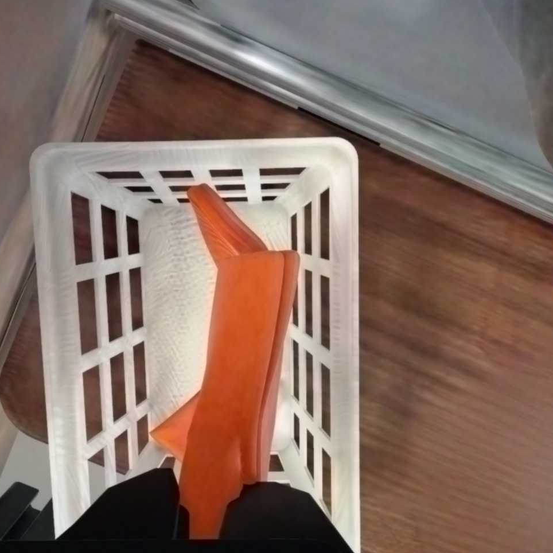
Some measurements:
[INFO] extra camera distance the spot at pixel x=134, y=409 compared to the spot at pixel x=162, y=506 (mm): 166
[INFO] more remote of the orange cloth located at x=247, y=374 and the white basket located at x=185, y=296: white basket
[INFO] est. distance the orange cloth located at x=247, y=374 to the white basket located at x=185, y=296 (mm): 163
[INFO] the spot at pixel x=365, y=499 farther than the spot at pixel x=81, y=454 by (mm): 60
[INFO] viewer distance to the spot at pixel x=77, y=436 (mm): 207
[INFO] the spot at pixel x=181, y=277 distance to camera (mm): 254
[INFO] true distance the spot at pixel x=365, y=499 to the spot at pixel x=181, y=277 (mm): 125
[INFO] the spot at pixel x=213, y=144 depth (from camera) (mm): 185
